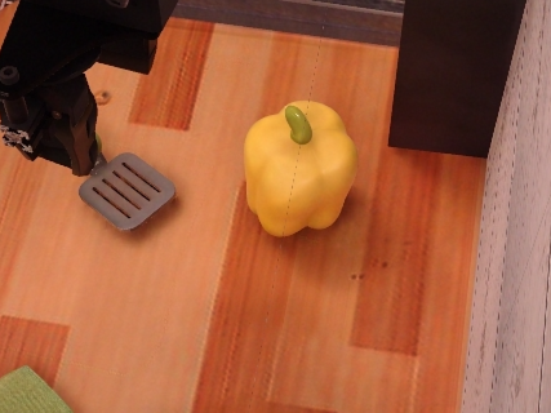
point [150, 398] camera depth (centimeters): 51.9
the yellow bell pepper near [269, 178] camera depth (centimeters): 51.8
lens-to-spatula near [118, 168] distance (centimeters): 57.5
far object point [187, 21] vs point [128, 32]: point [187, 21]
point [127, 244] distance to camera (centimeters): 55.8
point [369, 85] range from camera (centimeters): 60.3
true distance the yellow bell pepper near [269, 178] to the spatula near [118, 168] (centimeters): 9.0
